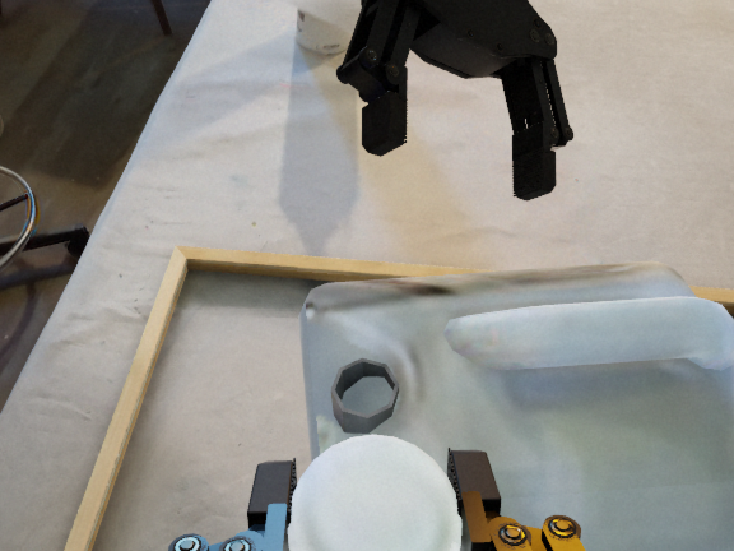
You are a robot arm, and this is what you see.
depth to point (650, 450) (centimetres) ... 25.0
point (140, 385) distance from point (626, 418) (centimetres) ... 33.4
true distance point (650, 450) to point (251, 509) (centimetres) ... 15.4
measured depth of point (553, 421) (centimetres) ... 25.7
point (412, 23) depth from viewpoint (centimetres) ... 28.4
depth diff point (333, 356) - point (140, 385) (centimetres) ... -19.9
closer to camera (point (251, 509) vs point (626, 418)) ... point (251, 509)
